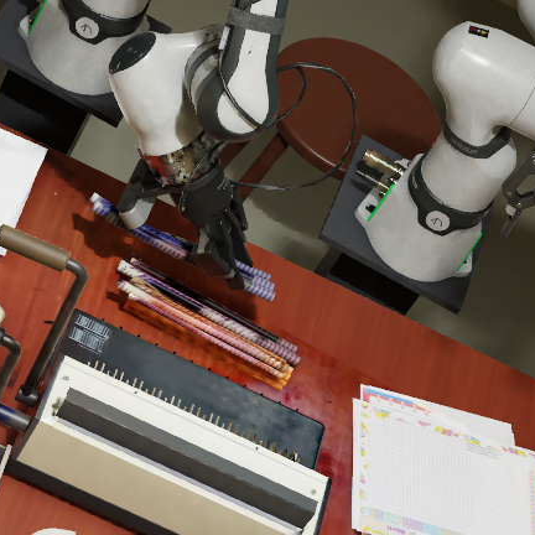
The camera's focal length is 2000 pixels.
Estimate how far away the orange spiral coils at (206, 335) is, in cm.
259.9
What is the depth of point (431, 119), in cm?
349.5
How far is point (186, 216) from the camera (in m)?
2.508
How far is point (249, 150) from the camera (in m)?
3.957
